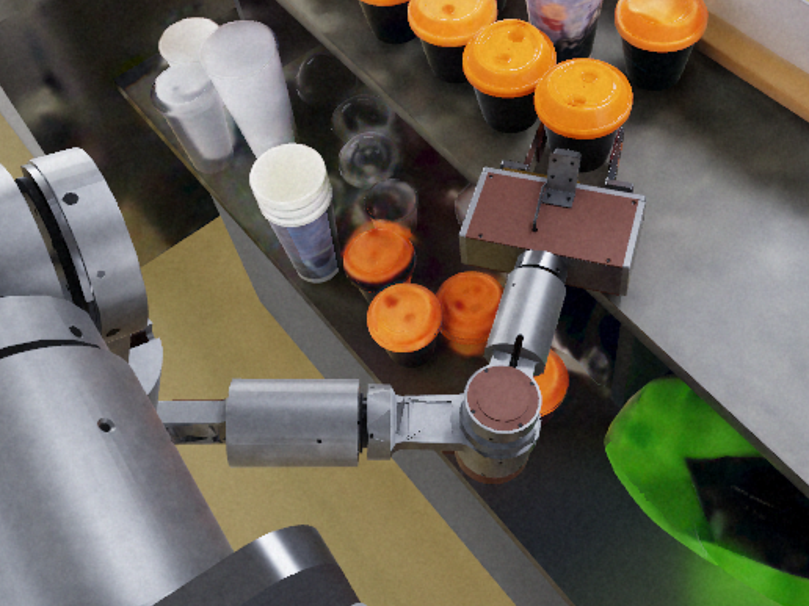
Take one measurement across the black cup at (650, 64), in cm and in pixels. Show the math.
Actual size ≈ 6.1 cm
Edges: (624, 62), (684, 68)
Size in the image = √((684 - 624)² + (68 - 62)²) = 60 px
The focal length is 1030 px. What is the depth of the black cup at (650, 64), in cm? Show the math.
Depth = focal length · actual size / size in the image = 1030 · 6.1 / 60 = 104.7 cm
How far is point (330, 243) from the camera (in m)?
1.296
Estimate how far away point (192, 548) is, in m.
0.363
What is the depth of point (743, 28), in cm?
105.8
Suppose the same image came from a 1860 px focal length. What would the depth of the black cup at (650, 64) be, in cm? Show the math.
Depth = focal length · actual size / size in the image = 1860 · 6.1 / 60 = 189.1 cm
